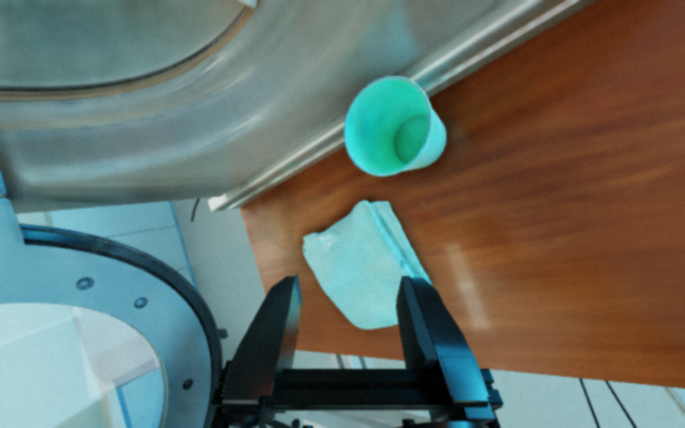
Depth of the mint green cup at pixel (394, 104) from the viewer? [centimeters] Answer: Somewhere near 14.6cm.
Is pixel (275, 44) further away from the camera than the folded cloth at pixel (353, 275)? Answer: No.
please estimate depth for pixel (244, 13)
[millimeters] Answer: 112mm from the camera.
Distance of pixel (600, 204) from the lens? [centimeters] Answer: The camera is 12.6cm from pixel (600, 204).
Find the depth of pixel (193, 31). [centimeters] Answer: I'd estimate 12.7cm.
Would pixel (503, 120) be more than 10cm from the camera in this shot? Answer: Yes.
